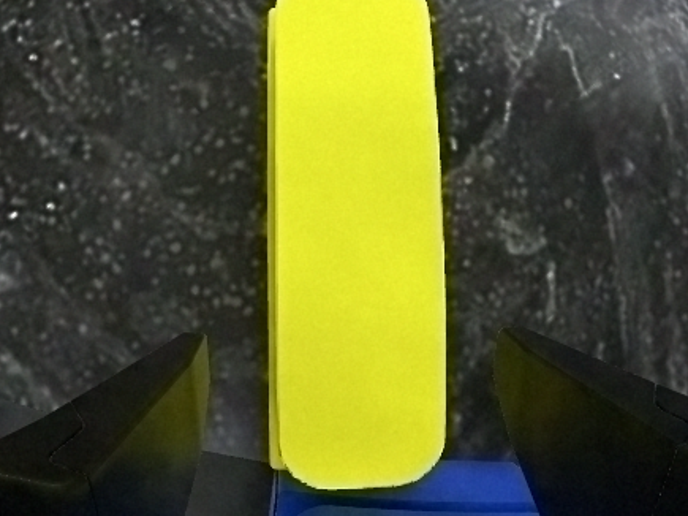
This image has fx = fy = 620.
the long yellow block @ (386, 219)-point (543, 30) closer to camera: The long yellow block @ (386, 219)
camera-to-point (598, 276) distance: 0.167 meters
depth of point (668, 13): 0.176 meters
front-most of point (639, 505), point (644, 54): Point (639, 505)
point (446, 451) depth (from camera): 0.160 meters
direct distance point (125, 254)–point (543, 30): 0.135 meters
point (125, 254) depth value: 0.155 meters
